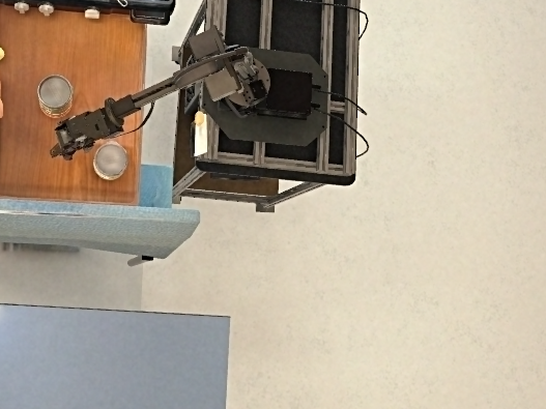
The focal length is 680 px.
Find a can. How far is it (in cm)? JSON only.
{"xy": [110, 153], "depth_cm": 131.9}
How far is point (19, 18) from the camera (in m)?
1.380
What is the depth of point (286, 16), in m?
1.515
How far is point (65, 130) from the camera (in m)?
1.148
